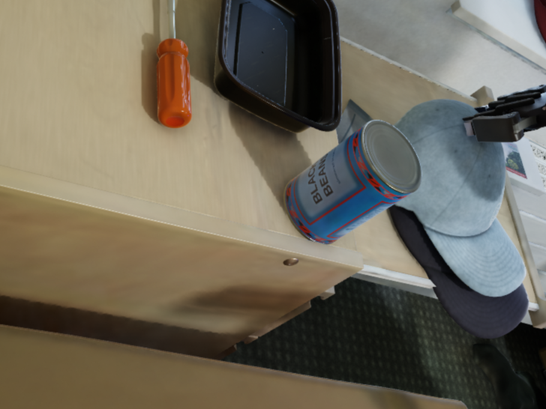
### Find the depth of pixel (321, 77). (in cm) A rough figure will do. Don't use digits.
Eighty centimetres

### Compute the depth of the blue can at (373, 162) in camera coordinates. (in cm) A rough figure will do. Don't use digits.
Sixty-four centimetres

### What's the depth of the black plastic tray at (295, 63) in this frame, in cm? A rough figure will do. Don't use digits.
Eighty-three centimetres

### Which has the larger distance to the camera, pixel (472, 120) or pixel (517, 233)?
Pixel (517, 233)

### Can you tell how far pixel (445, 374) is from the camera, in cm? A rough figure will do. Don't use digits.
One hundred ninety centimetres

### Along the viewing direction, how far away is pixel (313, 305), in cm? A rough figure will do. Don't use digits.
One hundred seventy-two centimetres

